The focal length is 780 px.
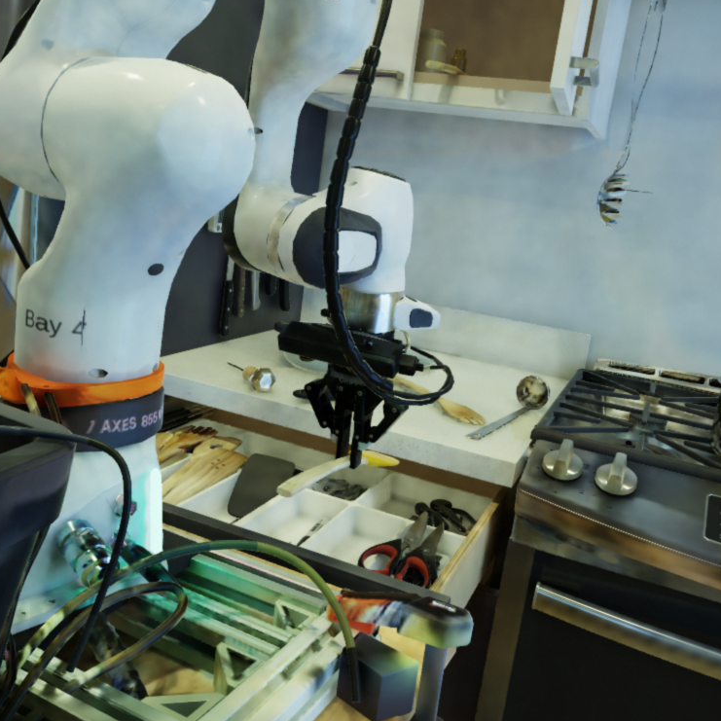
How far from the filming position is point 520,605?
3.538ft

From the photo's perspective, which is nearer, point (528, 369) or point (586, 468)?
point (586, 468)

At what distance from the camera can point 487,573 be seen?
62.75 inches

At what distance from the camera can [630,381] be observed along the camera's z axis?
1537 millimetres

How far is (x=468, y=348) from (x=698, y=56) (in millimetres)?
732

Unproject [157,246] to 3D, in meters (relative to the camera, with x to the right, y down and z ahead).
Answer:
(-0.145, -0.081, 0.555)

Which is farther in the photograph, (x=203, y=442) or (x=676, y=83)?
(x=676, y=83)

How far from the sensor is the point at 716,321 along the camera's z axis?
1.564 m

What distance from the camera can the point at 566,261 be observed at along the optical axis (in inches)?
65.20

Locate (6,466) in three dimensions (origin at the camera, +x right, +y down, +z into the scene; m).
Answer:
(-0.172, 0.052, 0.379)

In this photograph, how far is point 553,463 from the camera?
1.035m

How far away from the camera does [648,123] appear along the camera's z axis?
155.4 cm

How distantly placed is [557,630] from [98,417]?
2.438 feet

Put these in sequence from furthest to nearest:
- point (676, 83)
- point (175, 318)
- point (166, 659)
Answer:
point (676, 83) > point (175, 318) > point (166, 659)

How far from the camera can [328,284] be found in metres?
0.621

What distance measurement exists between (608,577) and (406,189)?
57.0 cm

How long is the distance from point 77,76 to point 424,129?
1.279m

